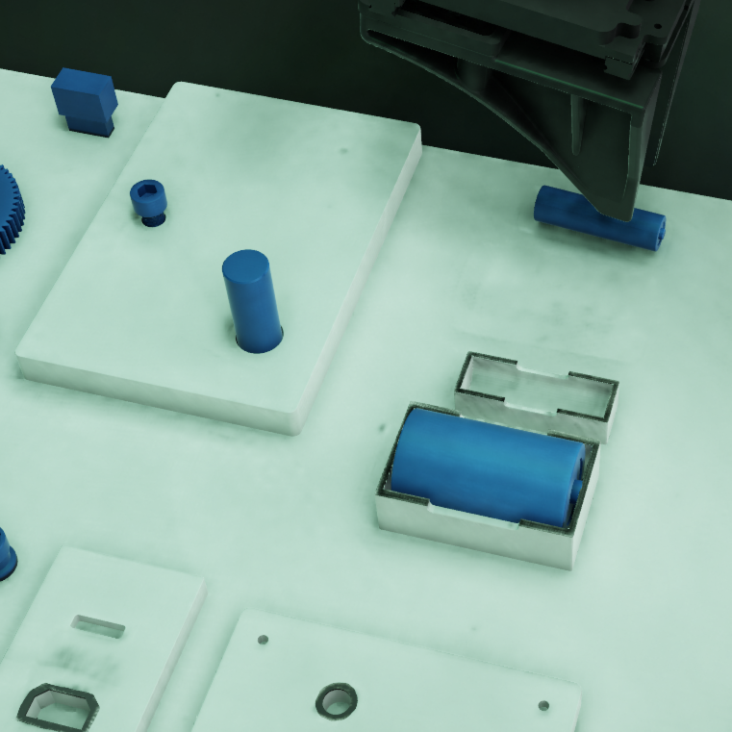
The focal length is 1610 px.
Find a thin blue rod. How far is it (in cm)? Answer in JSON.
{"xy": [570, 216], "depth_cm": 61.5}
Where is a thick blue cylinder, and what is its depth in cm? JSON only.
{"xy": [506, 459], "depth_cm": 51.6}
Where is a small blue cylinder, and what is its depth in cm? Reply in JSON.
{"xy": [154, 202], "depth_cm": 59.6}
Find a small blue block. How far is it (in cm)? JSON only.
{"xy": [95, 92], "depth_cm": 63.9}
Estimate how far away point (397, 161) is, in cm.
63.0
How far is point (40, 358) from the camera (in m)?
0.566
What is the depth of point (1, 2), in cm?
72.3
